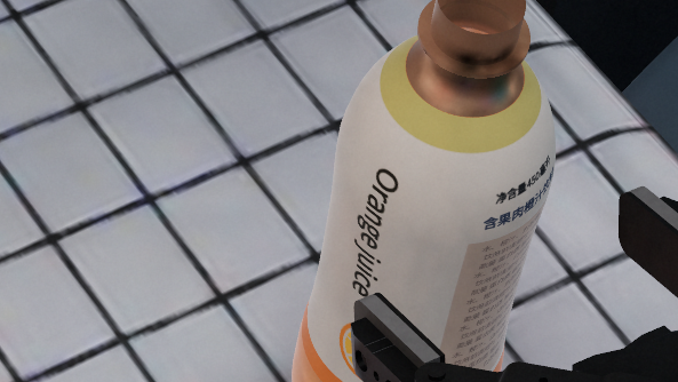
[request] How far off is the spot at (559, 280) from whoever took this picture? No need to be exact.
[reply] 106 centimetres or so.
[request] 50 centimetres — is the spot at (132, 256) closer than that to the camera?
[reply] nope
[request] Report the point-to-point distance between the spot at (559, 280) and the spot at (114, 283). No need to be exact.
[reply] Estimated: 15 centimetres.
[request] Depth to the spot at (268, 347), please. No need to be exact.
[reply] About 103 centimetres from the camera.
[request] Determine whether the spot at (38, 21) is positioned at a distance of less than 200 centimetres from the camera.
[reply] yep
[request] Depth to the spot at (253, 379), please. No need to be exact.
[reply] Roughly 102 centimetres from the viewpoint.
